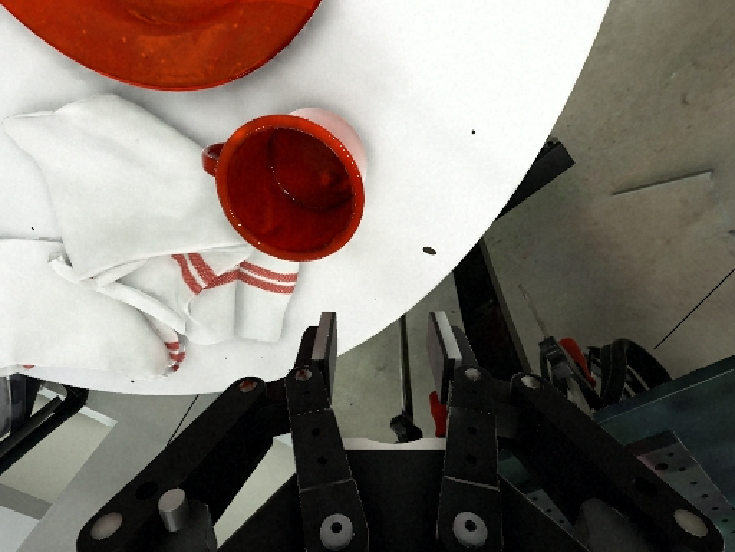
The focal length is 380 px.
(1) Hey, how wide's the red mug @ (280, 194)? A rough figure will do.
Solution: 11 cm, roughly.
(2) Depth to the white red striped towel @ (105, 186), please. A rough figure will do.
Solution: Depth: 31 cm.
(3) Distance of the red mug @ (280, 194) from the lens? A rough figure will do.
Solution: 30 cm.
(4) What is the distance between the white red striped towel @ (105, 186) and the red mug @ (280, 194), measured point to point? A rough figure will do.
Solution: approx 15 cm
